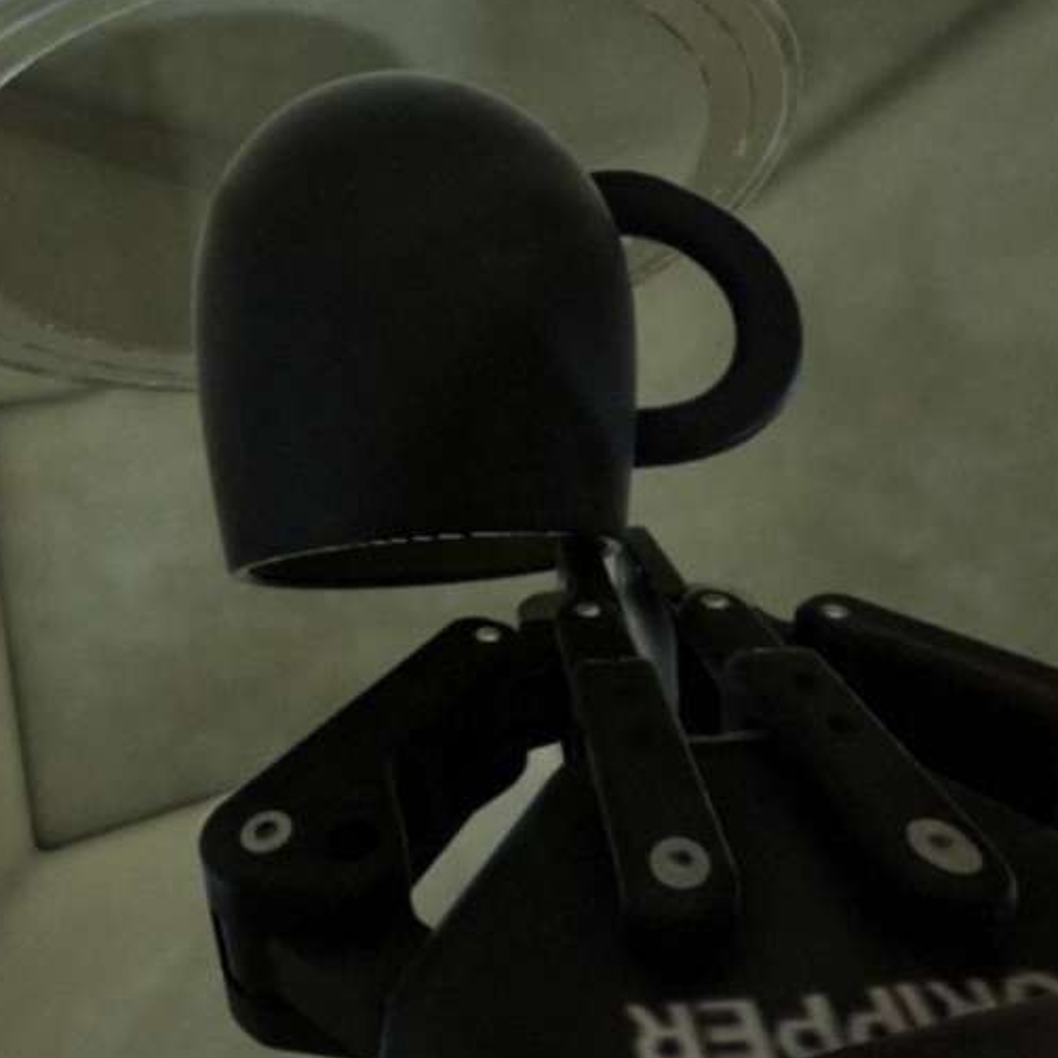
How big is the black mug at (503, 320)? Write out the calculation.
True span ≈ 13.3 cm
Edges: (191, 346), (796, 296)
Span in the image = √((796 − 191)² + (346 − 296)²) = 607 px
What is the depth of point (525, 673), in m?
0.116
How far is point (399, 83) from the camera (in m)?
0.142
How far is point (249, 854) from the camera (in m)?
0.077
